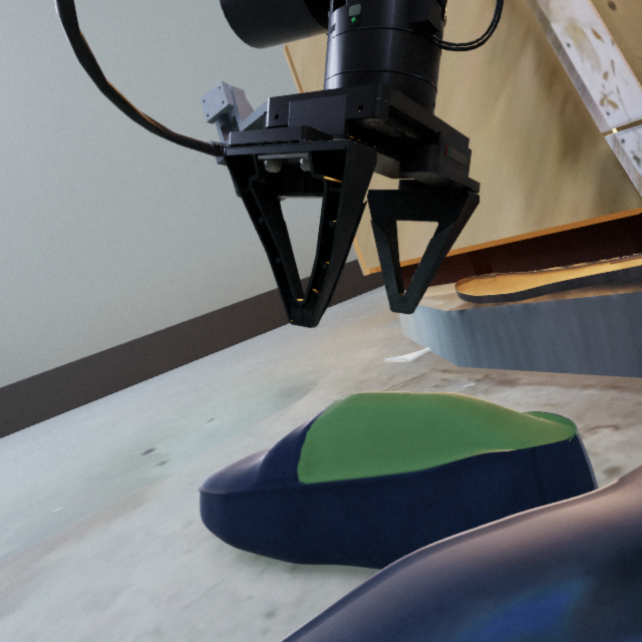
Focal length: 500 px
1. The brown shoe sole at <585, 277> is how far from the camera?
Its depth is about 0.392 m.
2. Say the depth of pixel <274, 290>.
It's 1.600 m away.
3. Does pixel <494, 117> sit beyond the 1 m mark from the camera?
no
4. From the camera, how far is pixel <427, 24>?
Somewhere near 0.225 m.
5. Now determine: pixel <336, 104> or pixel <470, 279>, which is farther from the camera?
It would be pixel <470, 279>.
6. What's the range from the camera to pixel <409, 35>?
It's 0.226 m away.
7. camera to pixel <362, 46> distance pls
Looks like 0.228 m.
